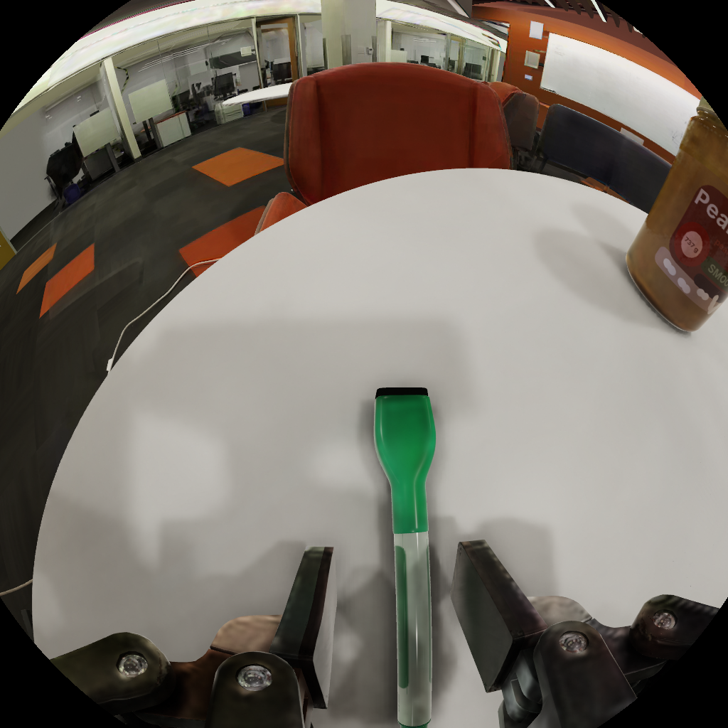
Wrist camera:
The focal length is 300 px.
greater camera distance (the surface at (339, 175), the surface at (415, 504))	The surface at (339, 175).
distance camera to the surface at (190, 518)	8.5 centimeters.
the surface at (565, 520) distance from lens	8.1 centimeters.
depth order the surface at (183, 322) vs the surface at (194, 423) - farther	The surface at (183, 322).
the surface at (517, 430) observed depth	10.1 centimeters.
